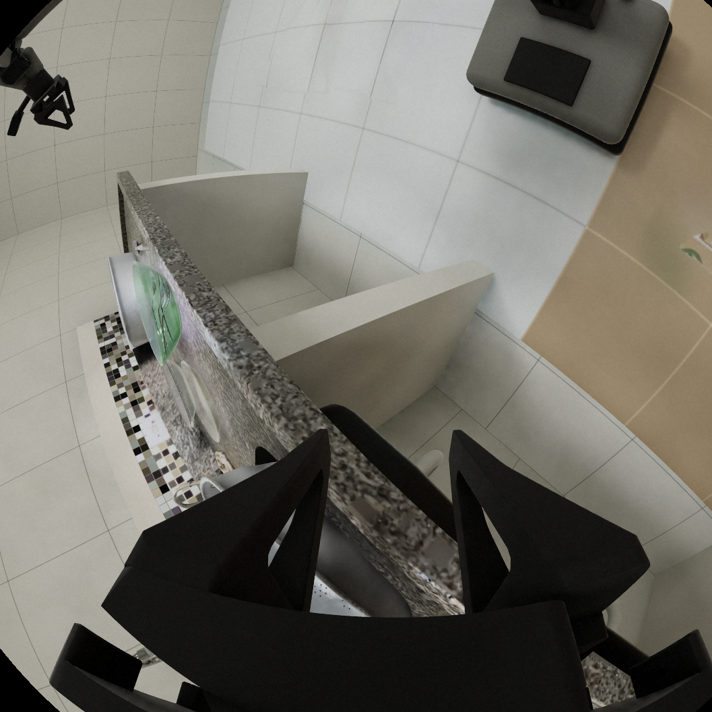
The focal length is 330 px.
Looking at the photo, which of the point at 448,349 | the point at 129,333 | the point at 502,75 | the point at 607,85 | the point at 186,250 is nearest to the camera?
the point at 607,85

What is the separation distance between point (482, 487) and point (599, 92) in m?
0.909

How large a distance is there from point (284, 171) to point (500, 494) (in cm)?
171.8

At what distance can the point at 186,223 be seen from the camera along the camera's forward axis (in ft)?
4.103

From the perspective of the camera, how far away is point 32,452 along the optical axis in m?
0.732

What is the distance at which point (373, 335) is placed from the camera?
0.708 meters

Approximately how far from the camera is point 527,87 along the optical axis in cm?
55.5

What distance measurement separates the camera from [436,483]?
1067mm

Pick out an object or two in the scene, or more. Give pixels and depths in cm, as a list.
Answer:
- clear plate (192, 386): 75.5 cm
- green plate (167, 337): 58.9 cm

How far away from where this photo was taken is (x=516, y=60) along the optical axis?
0.531 metres

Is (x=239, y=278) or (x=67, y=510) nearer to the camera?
(x=67, y=510)

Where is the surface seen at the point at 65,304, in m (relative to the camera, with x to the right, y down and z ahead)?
(-1.536, -0.262, 1.254)

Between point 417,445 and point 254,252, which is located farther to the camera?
point 254,252

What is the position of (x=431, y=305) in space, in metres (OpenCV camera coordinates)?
(0.193, -0.130, 0.826)

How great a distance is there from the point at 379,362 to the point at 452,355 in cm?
58.1

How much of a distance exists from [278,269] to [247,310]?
16.37 inches

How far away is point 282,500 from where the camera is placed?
6.7cm

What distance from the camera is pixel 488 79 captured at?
61.7 cm
